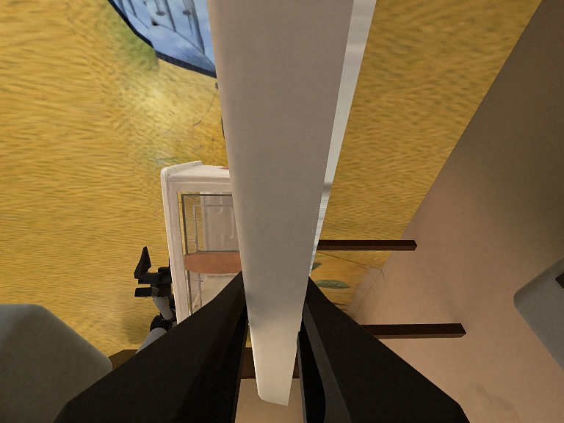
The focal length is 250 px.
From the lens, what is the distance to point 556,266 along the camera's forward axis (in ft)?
1.567

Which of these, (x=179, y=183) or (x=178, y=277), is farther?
(x=178, y=277)

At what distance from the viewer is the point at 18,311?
0.667 feet

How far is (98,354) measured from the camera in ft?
0.926

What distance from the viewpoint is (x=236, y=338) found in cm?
9.3

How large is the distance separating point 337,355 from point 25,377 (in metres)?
0.272

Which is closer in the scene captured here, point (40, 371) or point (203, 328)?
point (203, 328)

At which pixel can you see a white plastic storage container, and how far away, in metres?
(200, 173), 0.616 metres

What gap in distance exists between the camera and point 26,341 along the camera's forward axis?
19.6 cm

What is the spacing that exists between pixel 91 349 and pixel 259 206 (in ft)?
1.079

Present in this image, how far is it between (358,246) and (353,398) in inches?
48.99

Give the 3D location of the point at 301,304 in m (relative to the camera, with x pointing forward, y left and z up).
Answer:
(0.083, -0.006, -0.031)

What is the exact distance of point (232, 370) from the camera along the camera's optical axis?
87 millimetres

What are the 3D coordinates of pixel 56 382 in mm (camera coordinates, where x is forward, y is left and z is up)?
(222, 201, -152)

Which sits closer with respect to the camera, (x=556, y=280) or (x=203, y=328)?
(x=203, y=328)

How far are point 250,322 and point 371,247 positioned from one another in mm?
1227

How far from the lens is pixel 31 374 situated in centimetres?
19.8

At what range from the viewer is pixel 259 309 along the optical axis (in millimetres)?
90
